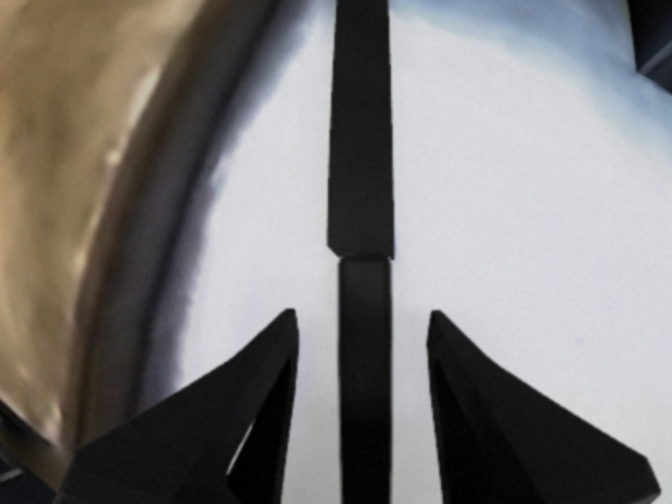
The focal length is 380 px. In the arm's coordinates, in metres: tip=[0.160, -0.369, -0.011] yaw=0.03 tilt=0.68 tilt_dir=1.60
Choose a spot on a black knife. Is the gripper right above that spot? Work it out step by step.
Black knife: pixel (370, 186)
Spot straight below the gripper: (363, 322)
Offset right in the picture ≈ 0.001 m
Offset up in the picture ≈ 0.048 m
Picture right, in the arm's axes = (cos(yaw), sin(yaw)) = (cos(0.03), sin(0.03)) = (1.000, 0.030)
Picture up, in the arm's axes = (-sin(yaw), cos(yaw)) = (-0.030, 1.000)
Move = offset right × picture right + offset up × picture up = 0.001 × (1.000, 0.030) + 0.048 × (-0.030, 1.000) = (0.000, 0.048) m
Goal = tip + move = (0.160, -0.369) + (0.000, 0.048) = (0.160, -0.321) m
Length of the move = √(0.000² + 0.048²) = 0.048 m
Lined up (within 0.02 m)? 0.048 ≥ 0.02, so no
